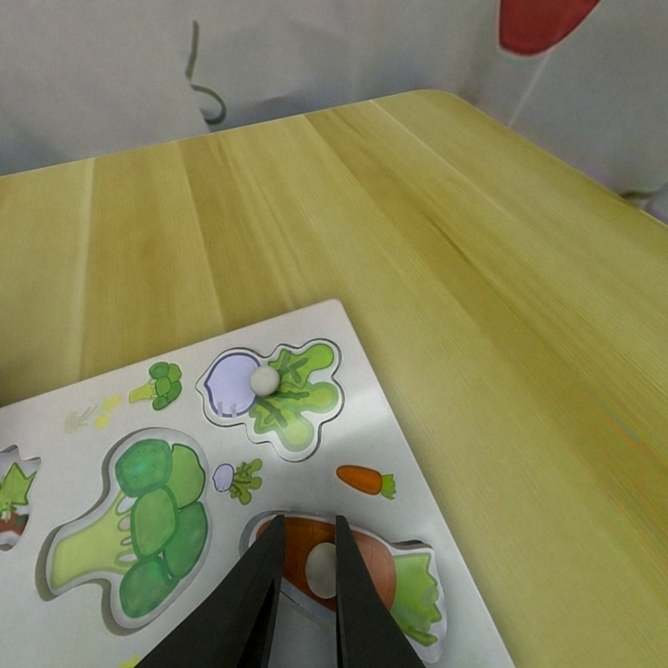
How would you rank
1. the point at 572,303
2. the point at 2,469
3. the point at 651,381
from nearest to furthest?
1. the point at 2,469
2. the point at 651,381
3. the point at 572,303

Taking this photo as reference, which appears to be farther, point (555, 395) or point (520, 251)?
point (520, 251)

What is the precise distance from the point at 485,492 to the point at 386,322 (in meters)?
0.094

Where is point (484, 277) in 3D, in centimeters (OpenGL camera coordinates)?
(10.3, 3.9, -16.0)

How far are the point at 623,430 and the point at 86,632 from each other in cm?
23.4

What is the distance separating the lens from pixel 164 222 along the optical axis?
0.619 feet

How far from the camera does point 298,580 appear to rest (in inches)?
3.29

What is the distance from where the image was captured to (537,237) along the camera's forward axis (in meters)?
0.177

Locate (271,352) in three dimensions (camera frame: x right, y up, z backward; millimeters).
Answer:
(-33, -10, -122)

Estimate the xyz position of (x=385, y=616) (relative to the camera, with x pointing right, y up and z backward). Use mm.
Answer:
(9, -51, -42)

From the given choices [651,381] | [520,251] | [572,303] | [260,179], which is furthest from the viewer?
[260,179]

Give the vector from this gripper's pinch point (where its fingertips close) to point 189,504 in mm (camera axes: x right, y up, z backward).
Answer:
(-52, -3, -17)

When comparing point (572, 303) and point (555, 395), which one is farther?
point (572, 303)

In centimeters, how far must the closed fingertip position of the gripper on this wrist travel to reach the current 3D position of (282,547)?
1.0

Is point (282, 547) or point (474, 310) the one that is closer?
point (282, 547)

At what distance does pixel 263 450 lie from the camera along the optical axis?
0.103 meters

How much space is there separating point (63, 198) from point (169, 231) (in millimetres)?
115

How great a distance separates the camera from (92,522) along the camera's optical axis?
9.4 centimetres

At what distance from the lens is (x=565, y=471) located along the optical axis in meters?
0.107

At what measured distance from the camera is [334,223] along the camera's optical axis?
186mm

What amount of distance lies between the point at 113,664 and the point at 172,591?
0.020 meters

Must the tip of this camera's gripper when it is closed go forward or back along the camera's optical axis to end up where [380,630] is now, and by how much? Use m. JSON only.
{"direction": "back", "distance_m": 0.041}

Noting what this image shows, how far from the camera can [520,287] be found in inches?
6.11

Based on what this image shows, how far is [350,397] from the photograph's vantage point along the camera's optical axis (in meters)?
0.113

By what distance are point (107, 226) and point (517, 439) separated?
0.311 m

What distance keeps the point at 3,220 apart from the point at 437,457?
1.191 feet

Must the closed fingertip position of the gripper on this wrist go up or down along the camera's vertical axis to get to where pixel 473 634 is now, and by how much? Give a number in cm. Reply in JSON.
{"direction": "down", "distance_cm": 3.4}
